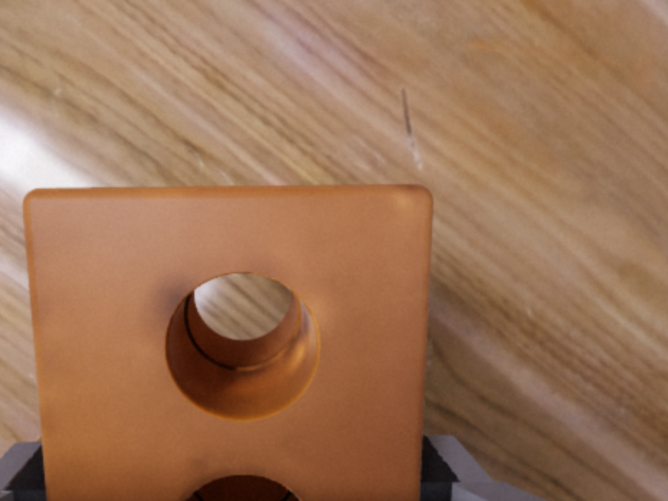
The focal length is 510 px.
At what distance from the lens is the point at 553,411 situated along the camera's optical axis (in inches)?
10.84

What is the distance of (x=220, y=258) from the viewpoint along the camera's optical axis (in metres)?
0.063

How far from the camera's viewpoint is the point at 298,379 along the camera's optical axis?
0.071m

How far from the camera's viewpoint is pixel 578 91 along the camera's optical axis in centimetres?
26.6

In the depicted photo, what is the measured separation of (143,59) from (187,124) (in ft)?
0.110

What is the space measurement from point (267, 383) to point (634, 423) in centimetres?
27.4

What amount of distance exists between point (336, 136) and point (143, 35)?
9.6 cm

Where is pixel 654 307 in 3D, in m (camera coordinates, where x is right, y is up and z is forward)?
(0.157, -0.030, 0.284)

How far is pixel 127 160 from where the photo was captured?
8.52 inches

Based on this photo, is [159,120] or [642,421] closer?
[159,120]

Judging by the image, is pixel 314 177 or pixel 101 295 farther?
pixel 314 177

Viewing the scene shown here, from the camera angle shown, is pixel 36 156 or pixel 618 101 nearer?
pixel 36 156

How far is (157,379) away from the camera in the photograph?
6.3 cm

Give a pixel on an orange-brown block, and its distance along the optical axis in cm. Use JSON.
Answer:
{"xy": [174, 488], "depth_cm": 6.6}

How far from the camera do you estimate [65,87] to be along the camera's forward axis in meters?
0.208

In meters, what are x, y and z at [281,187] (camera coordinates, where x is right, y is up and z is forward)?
(-0.007, 0.008, 0.065)

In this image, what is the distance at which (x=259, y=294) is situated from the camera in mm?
235

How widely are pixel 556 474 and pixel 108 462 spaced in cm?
27.2
